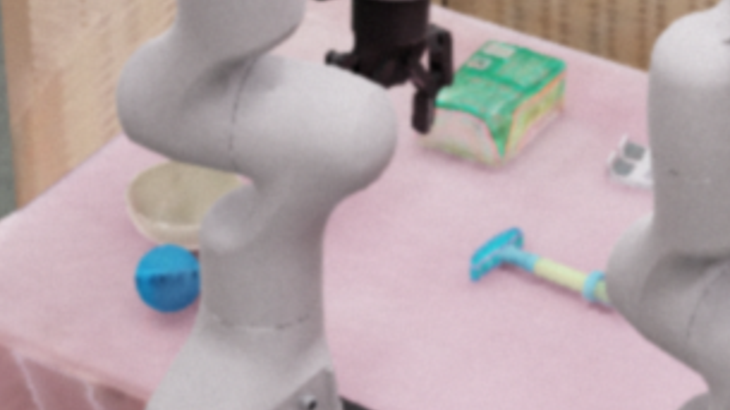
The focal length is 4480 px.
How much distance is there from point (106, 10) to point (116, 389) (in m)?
1.146

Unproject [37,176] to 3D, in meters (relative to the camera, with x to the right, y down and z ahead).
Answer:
(-0.397, -0.035, 5.421)

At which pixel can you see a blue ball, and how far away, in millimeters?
(175, 276), 4249 millimeters

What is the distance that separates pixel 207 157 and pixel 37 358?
1.379 feet

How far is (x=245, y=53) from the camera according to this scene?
3.807 metres

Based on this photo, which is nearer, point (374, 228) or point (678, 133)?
point (678, 133)

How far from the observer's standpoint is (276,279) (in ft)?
12.993

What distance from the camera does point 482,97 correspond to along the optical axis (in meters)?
4.492

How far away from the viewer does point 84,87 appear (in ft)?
17.508

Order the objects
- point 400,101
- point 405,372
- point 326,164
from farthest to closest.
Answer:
point 400,101 > point 405,372 > point 326,164

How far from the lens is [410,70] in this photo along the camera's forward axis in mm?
4290

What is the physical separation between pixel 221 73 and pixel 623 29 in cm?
124.5

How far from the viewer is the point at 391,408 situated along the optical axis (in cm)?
416.0

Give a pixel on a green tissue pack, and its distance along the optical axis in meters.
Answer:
(479, 116), 4.465 meters

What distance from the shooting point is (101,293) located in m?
4.318

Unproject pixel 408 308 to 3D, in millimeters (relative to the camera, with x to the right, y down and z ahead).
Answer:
(41, 98, 4290)

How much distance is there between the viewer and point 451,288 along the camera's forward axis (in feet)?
14.156

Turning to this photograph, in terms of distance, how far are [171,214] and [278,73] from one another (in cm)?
55.0

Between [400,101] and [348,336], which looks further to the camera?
[400,101]
